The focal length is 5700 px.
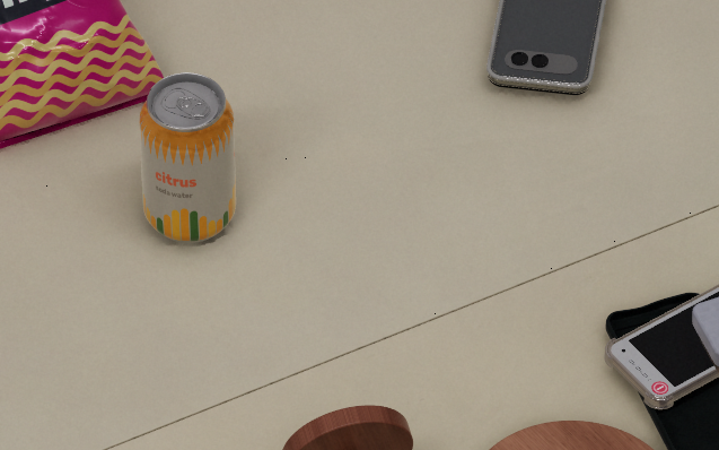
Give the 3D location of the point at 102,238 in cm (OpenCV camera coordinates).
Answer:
(-17.9, 0.9, 396.9)

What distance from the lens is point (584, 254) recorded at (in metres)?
3.957

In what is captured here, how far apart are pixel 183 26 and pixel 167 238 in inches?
8.12

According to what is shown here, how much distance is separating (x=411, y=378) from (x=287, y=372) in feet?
0.278

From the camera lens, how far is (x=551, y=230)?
3.973 meters

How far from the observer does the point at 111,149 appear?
4.026 metres

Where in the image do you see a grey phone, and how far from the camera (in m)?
(551, 1), 4.097 m

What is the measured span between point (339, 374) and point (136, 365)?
139mm

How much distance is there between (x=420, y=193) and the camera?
13.113 ft

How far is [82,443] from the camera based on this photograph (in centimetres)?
384.2

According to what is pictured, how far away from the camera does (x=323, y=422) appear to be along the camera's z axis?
12.277 ft

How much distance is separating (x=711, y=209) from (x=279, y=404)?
350 millimetres

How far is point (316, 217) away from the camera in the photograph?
3981 millimetres

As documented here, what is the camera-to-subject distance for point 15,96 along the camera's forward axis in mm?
3994

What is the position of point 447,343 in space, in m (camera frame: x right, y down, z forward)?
(0.060, 0.081, 3.902)
